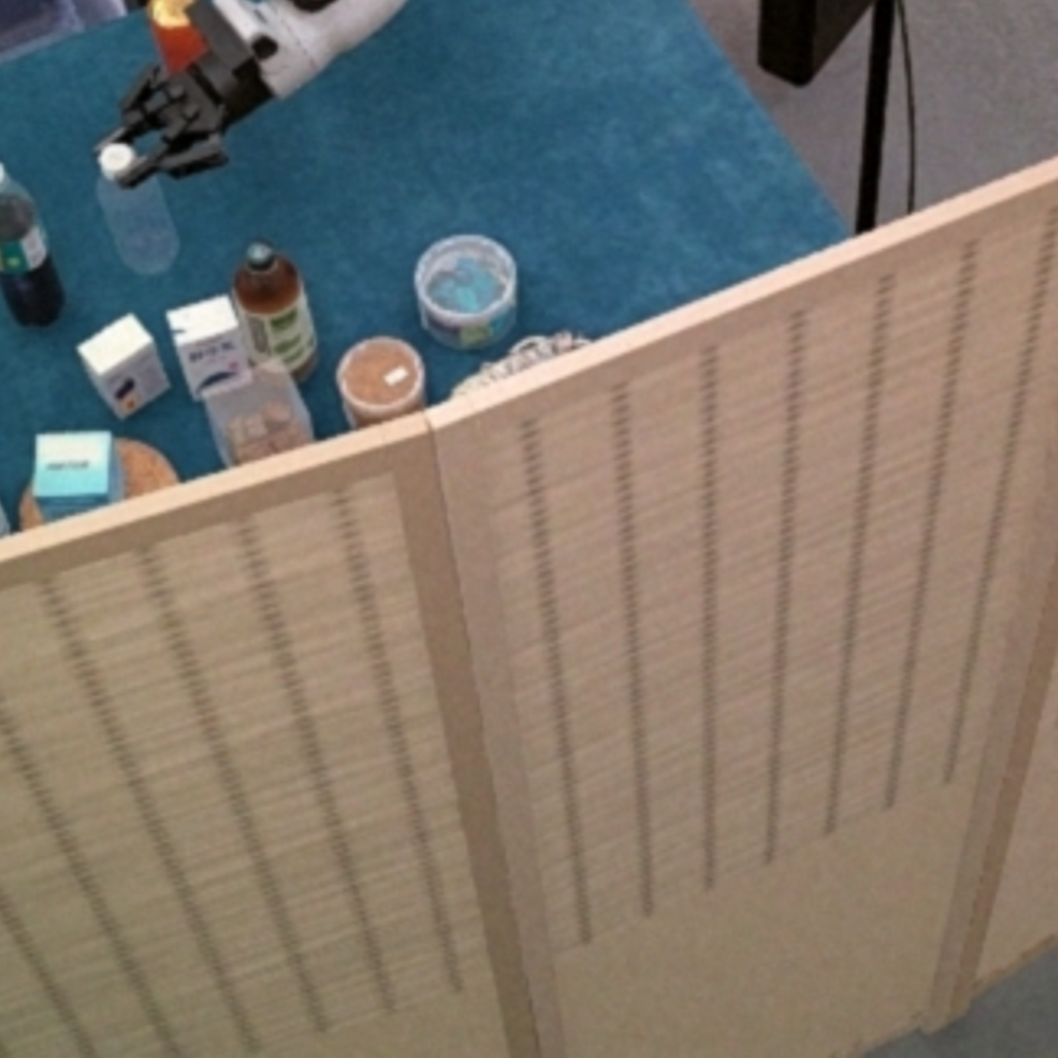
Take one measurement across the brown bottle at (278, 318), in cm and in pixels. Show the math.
Real size ≈ 6.8 cm
Edges: (241, 328), (309, 311)
Apparent size = √((309 − 241)² + (328 − 311)²) = 70 px
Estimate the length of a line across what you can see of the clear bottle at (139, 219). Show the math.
Real size ≈ 6.2 cm
Edges: (111, 230), (169, 209)
Apparent size = √((169 − 111)² + (230 − 209)²) = 62 px
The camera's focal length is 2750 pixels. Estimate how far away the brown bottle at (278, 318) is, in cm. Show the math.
Depth = focal length × real size / apparent size = 2750 × 6.8 / 70 = 267.1 cm
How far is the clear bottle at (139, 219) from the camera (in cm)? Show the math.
Depth = focal length × real size / apparent size = 2750 × 6.2 / 62 = 275.0 cm
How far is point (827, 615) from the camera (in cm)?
208.9
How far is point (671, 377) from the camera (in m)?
1.69
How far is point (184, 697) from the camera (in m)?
1.78
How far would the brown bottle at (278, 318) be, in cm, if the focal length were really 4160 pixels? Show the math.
Depth = focal length × real size / apparent size = 4160 × 6.8 / 70 = 404.1 cm
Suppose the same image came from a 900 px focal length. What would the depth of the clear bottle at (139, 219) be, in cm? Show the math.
Depth = focal length × real size / apparent size = 900 × 6.2 / 62 = 90.0 cm
